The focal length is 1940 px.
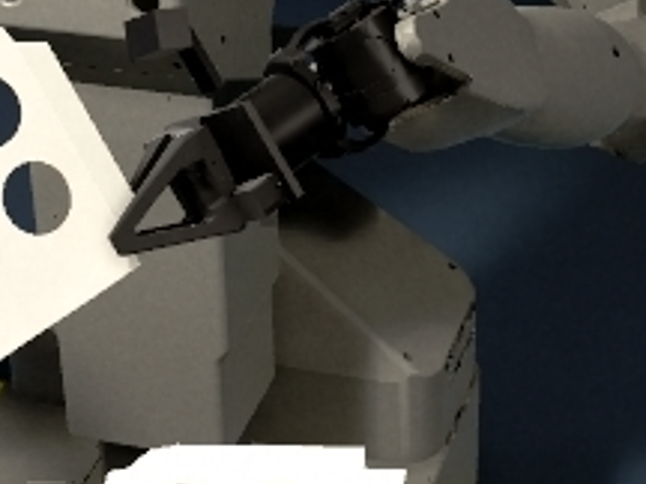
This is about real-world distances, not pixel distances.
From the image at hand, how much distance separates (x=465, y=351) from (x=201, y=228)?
94.2 cm

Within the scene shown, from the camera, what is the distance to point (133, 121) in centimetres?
166.6

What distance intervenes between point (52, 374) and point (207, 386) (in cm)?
33.0

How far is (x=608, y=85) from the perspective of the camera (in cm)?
142.8

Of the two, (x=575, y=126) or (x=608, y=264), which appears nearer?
(x=575, y=126)

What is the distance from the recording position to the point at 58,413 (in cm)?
207.2

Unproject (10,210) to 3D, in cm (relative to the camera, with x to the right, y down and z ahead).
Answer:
(-47.8, -4.8, 294.5)

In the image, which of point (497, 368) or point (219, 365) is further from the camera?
point (497, 368)

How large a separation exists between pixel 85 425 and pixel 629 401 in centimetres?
88.2

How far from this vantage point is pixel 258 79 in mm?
1738

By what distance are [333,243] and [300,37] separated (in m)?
0.809

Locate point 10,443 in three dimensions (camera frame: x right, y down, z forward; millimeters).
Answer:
(-330, 213, 2027)

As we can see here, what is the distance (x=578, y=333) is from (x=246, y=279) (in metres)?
0.941

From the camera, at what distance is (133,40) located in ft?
3.848

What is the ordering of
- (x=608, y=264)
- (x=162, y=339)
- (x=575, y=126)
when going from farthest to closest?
(x=608, y=264)
(x=162, y=339)
(x=575, y=126)

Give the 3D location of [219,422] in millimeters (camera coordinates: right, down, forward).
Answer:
(-97, 170, 1810)

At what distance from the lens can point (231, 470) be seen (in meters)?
1.131

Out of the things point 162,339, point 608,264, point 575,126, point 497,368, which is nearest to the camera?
point 575,126

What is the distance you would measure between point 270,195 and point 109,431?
0.761m

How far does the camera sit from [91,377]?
1.827 meters

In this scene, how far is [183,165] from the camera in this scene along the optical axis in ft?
3.761

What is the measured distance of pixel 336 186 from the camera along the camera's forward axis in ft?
6.797

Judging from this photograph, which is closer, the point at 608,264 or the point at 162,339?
the point at 162,339
